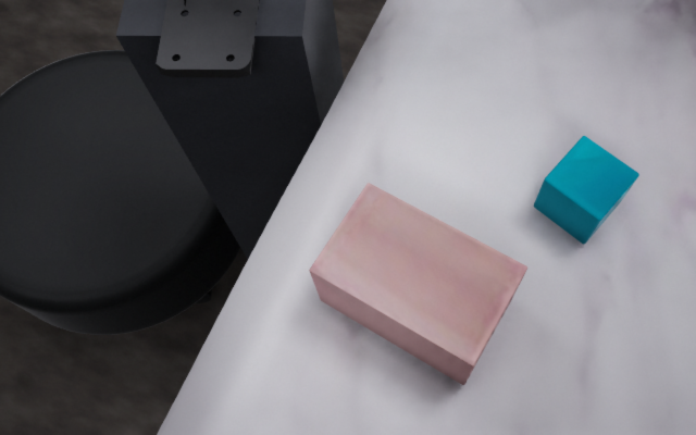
(1) need distance the teal cube @ (600, 189) to the light pink box @ (398, 296)
(Unit: cm) Round it. Reply in plain English.
Solution: roughly 13 cm
(2) Need to know if the teal cube @ (600, 189) is further from the camera than the point at (375, 34). Write 1 for yes and 0 for no.
Solution: 0
(3) Estimate depth: the light pink box @ (398, 296). (Unit: cm) Round it. Reply in plain English.
Solution: Roughly 37 cm from the viewpoint.
(4) hey which is further back, the point at (81, 417) or the point at (365, 409)
Reply in plain English.
Solution: My answer is the point at (81, 417).
(5) which is deeper the point at (99, 291) or the point at (423, 263)
Reply in plain English.
Solution: The point at (99, 291) is the farther one.
(6) From where the camera stands, is the point at (234, 99) or the point at (293, 223) closer? Reply in plain English.
Solution: The point at (293, 223) is closest.
